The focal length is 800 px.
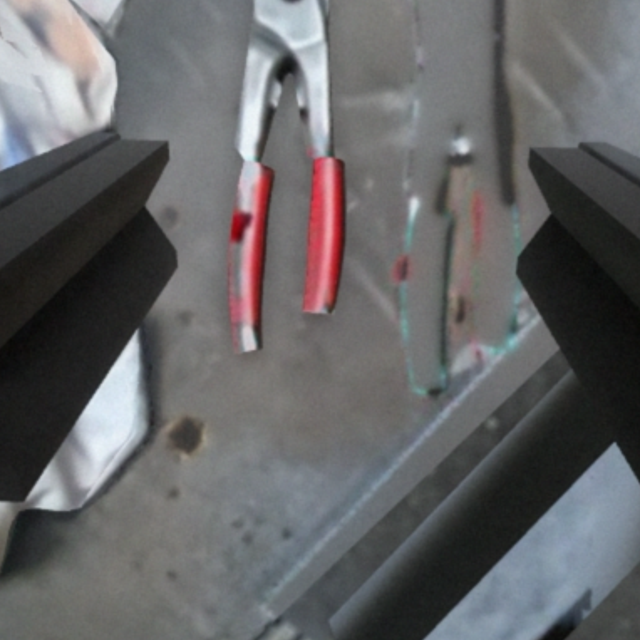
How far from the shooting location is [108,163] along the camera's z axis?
106 millimetres

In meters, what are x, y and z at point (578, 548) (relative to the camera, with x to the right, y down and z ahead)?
(0.096, 0.085, 0.287)

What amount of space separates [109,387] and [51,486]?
0.147 ft

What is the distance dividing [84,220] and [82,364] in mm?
15

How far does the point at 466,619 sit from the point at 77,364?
23.8cm

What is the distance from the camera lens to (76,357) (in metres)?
0.086

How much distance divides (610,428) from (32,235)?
0.059 meters

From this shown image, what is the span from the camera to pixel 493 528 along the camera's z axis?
30.6cm

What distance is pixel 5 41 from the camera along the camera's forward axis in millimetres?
297

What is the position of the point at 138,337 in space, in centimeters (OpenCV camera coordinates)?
(-7.5, 0.8, 33.4)

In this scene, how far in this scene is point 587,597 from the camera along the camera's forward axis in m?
0.288

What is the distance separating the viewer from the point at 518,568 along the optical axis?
0.285m

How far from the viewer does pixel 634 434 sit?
0.242 ft

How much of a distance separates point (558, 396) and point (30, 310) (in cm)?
30.6

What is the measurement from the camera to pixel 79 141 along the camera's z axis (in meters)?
0.117

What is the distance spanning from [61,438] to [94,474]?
25.3 cm

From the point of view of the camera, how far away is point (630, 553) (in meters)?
0.288

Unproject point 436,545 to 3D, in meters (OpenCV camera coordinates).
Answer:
(0.050, 0.096, 0.332)
